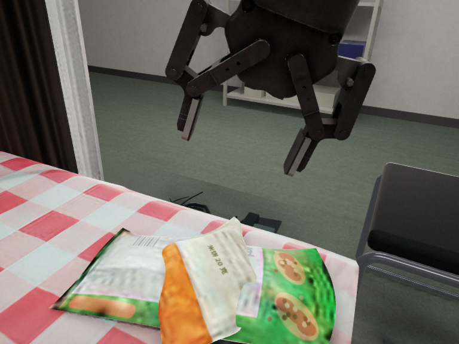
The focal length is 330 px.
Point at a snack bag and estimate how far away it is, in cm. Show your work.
Pixel: (272, 301)
Edge pixels: (239, 294), (335, 298)
Span in pixels = √((335 − 239)² + (298 − 294)²) = 96 px
True span ≈ 7.3 cm
Depth = focal length × true span ÷ span in pixels = 330 × 7.3 ÷ 96 = 25.1 cm
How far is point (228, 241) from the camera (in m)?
0.283
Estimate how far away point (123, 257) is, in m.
0.281
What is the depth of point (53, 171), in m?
0.444
